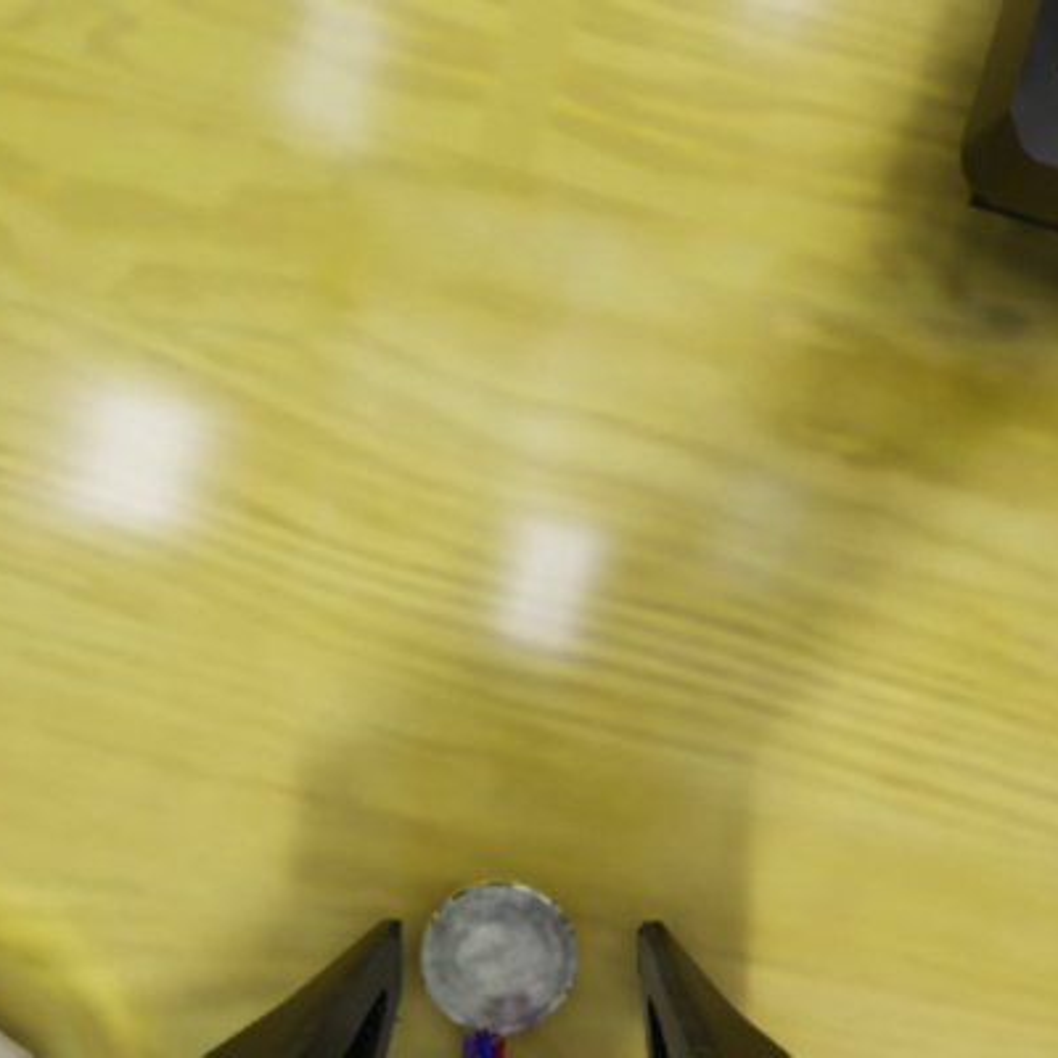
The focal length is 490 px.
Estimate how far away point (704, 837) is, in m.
0.12
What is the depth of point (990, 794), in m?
0.12
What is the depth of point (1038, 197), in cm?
8.6
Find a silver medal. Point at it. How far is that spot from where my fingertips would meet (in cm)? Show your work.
Where the fingertips would meet: at (521, 942), depth: about 11.2 cm
Silver medal: at (490, 948), depth: about 11.6 cm
Ahead = object depth - fingertip depth = 11.6 - 11.2 = 0.4 cm
Right of the fingertips: about -0.8 cm
Down from the fingertips: about 0.4 cm
Straight-line distance = sqrt(ahead^2 + right^2 + down^2) = sqrt(0.4^2 + (-0.8)^2 + 0.4^2) = 1.0 cm
